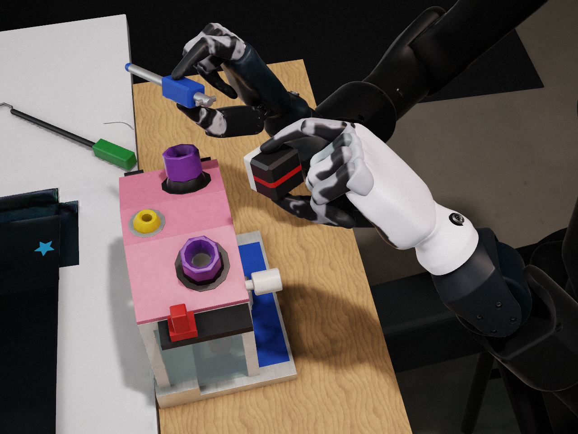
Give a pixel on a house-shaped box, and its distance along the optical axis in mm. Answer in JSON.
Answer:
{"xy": [214, 353], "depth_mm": 818}

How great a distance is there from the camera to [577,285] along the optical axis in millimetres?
924

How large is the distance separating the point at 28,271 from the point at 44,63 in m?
0.401

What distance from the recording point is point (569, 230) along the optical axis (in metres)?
0.934

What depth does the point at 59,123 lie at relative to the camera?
114.6 cm

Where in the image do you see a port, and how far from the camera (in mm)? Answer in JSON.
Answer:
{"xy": [202, 256], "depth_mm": 770}

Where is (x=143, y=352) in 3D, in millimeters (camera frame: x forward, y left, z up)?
(903, 159, -148)

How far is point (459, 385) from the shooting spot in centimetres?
167.7

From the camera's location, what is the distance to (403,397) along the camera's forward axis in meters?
1.666

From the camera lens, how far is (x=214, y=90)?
1.175 metres

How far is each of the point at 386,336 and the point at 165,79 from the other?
52.0 cm

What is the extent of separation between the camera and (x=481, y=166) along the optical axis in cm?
206.4

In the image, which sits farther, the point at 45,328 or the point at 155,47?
the point at 155,47

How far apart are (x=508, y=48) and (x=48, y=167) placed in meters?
1.618

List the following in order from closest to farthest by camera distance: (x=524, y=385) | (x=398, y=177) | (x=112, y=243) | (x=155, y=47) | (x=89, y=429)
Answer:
(x=398, y=177), (x=89, y=429), (x=112, y=243), (x=524, y=385), (x=155, y=47)

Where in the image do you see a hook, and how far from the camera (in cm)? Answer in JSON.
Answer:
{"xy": [103, 148], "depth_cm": 108.0}

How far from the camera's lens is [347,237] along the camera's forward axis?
0.993 m

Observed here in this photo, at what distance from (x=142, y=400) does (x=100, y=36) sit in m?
0.631

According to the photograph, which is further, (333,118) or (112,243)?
(112,243)

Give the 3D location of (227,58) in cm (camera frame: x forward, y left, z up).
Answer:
(78.2, 5.8, 14.9)
